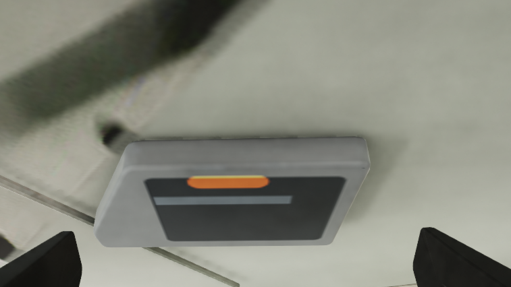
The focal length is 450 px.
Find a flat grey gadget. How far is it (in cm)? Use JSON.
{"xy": [183, 213], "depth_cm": 15.2}
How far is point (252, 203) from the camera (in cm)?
14.6
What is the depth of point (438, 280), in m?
0.10
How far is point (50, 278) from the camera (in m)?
0.10
